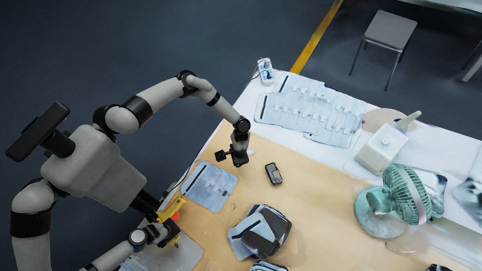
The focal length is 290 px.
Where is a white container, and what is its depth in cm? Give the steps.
Position in the image: (369, 158)
Endpoints: (365, 169), (398, 129)
Size in pixels = √((398 − 365)² + (169 − 129)²) = 52 px
True size ≈ 22.7 cm
Depth = focal length × true size / size in pixels = 290 × 22.7 / 52 = 126.6 cm
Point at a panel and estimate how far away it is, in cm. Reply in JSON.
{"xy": [249, 240], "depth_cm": 120.7}
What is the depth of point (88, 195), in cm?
97.2
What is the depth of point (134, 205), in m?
1.427
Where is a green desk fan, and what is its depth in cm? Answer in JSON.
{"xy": [375, 206], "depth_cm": 104.8}
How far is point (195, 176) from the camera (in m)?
1.432
